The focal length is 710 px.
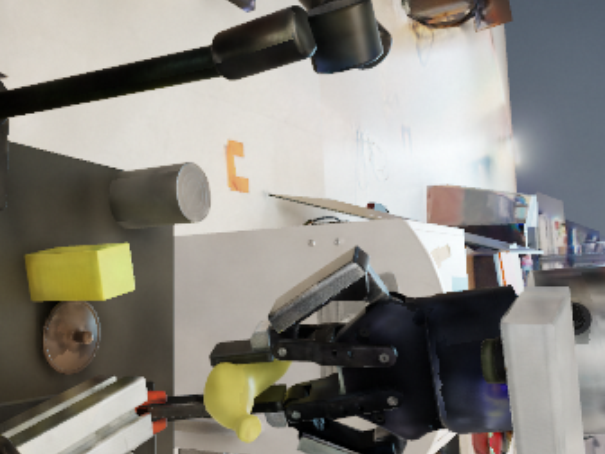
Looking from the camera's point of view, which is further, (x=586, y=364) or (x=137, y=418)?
(x=137, y=418)

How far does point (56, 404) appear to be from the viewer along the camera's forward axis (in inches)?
16.28

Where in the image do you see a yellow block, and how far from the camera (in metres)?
(108,278), 0.412 metres

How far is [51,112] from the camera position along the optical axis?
1.428 m

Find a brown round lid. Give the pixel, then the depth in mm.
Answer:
(71,335), 449 mm

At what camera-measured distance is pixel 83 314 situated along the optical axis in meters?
0.461

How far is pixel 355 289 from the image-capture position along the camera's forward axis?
1.257ft

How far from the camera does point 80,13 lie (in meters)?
1.528

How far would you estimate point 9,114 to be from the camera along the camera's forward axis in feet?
1.294

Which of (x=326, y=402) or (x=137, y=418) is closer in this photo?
(x=326, y=402)

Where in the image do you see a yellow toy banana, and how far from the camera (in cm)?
[233,395], 38.8 cm

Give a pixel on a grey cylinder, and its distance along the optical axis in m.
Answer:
[146, 188], 0.490 m

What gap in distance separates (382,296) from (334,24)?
0.152m

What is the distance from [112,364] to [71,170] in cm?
14.0

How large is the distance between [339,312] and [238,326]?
12.6cm

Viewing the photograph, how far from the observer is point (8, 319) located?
0.418 meters

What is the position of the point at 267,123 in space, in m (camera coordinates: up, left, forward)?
(0.334, 0.114, 2.292)

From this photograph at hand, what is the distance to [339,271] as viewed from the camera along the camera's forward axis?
380 mm

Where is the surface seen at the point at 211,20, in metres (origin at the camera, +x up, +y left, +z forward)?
(0.592, 0.261, 2.027)

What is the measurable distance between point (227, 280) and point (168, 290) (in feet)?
0.844

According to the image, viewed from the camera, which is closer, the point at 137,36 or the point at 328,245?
the point at 328,245
